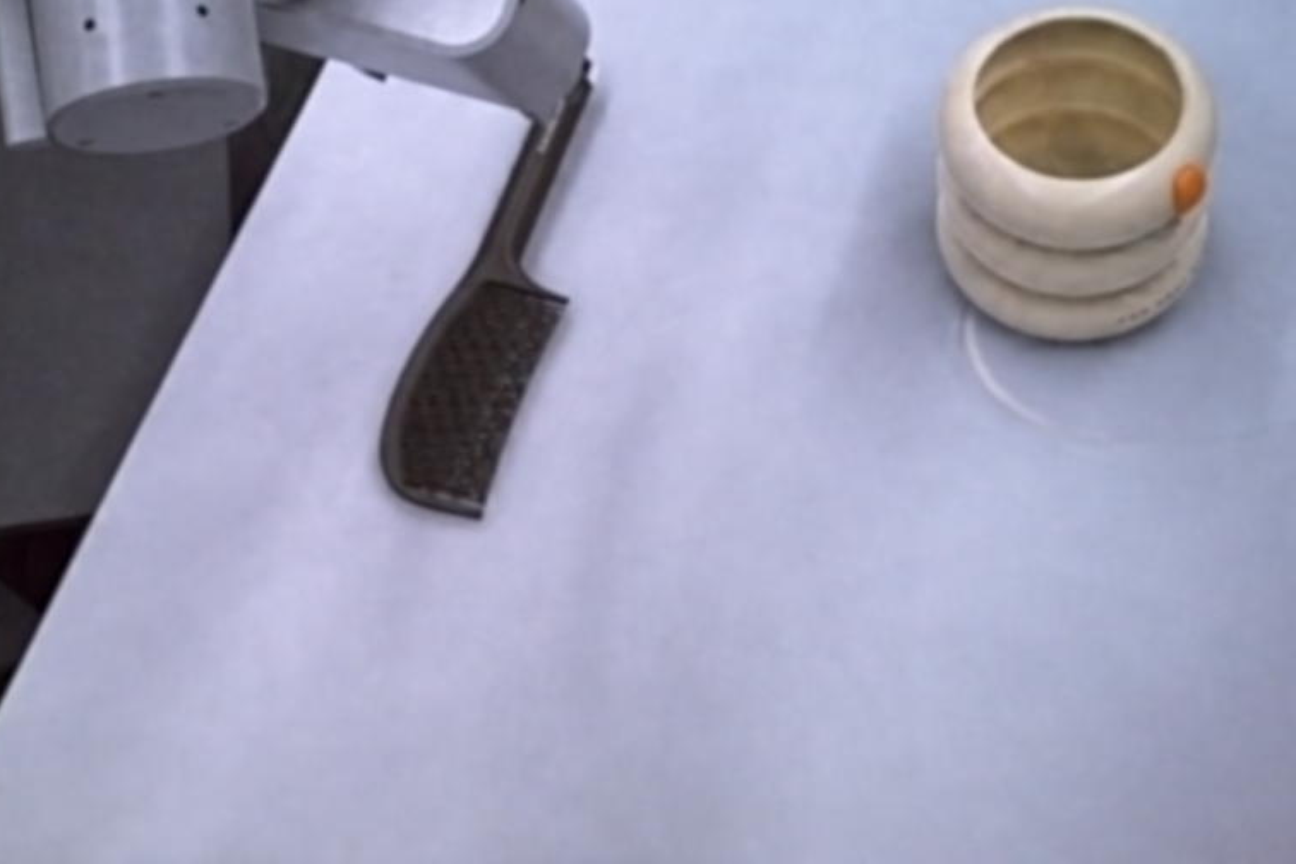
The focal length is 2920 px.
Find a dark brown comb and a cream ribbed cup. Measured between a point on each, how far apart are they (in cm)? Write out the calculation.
Dark brown comb: at (436, 395), depth ≈ 116.4 cm
Cream ribbed cup: at (1056, 119), depth ≈ 118.4 cm
Gap across the image ≈ 27.5 cm
Depth gap = 118.4 − 116.4 = 2.0 cm
Straight-line distance = √(gap across the image² + depth gap²) = √(27.5² + 2.0²) = 27.6 cm
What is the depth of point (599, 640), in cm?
109.9
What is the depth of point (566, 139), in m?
1.219
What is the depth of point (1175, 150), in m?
1.072
